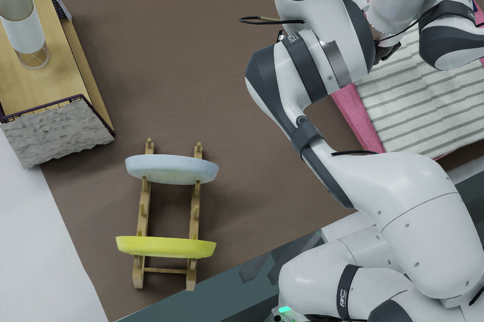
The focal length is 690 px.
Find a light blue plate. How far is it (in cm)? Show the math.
Location: (166, 171)
Opposite edges: (126, 166), (217, 172)
Apparent size = sqrt((217 - 126)^2 + (172 - 166)^2) = 91 px
Actual size ≈ 17.3 cm
Depth = focal length * actual size / apparent size = 690 * 17.3 / 91 = 131.2 cm
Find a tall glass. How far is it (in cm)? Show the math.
Location: (23, 32)
Opposite edges: (8, 37), (41, 27)
Apparent size = sqrt((41 - 8)^2 + (37 - 27)^2) = 34 px
Actual size ≈ 6.2 cm
Depth = focal length * actual size / apparent size = 690 * 6.2 / 34 = 125.8 cm
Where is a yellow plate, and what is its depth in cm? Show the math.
Location: (162, 245)
Opposite edges: (116, 244), (214, 250)
Apparent size = sqrt((214 - 116)^2 + (250 - 244)^2) = 98 px
Actual size ≈ 17.1 cm
Depth = focal length * actual size / apparent size = 690 * 17.1 / 98 = 120.4 cm
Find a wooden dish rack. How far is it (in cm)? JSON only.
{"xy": [190, 280], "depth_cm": 130.3}
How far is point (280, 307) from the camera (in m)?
1.505
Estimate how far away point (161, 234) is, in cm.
143.2
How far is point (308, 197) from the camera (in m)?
1.510
